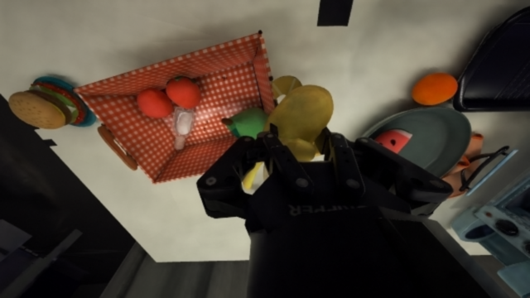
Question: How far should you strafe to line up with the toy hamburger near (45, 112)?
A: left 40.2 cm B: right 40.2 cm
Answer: A

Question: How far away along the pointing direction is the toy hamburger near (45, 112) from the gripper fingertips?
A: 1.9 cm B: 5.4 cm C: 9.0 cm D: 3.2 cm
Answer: C

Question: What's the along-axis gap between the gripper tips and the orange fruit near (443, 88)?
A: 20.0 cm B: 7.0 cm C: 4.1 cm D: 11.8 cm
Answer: D

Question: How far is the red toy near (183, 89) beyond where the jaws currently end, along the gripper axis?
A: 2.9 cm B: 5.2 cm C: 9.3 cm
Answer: C

